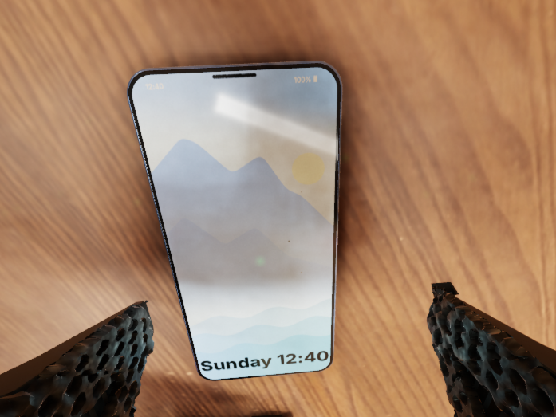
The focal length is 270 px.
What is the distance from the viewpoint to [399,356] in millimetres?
165

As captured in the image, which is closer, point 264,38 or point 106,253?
point 264,38

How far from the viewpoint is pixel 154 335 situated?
0.152 m

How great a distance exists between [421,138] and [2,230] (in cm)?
18.6

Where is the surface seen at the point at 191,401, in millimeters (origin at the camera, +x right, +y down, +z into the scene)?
(-53, 121, 176)

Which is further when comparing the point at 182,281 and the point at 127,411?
the point at 182,281

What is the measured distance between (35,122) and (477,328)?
0.527 ft

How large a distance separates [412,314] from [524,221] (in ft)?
0.242

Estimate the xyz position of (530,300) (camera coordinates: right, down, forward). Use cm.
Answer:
(14.4, 5.2, 15.0)

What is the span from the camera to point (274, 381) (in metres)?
0.171

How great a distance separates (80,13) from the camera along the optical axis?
9.3 cm

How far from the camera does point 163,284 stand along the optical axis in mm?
139

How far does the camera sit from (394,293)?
0.145 metres

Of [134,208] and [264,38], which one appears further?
[134,208]

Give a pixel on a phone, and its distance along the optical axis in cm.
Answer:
[275, 142], 10.2 cm

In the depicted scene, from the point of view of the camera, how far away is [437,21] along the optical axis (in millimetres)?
95

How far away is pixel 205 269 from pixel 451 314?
95 millimetres

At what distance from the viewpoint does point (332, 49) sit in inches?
3.85
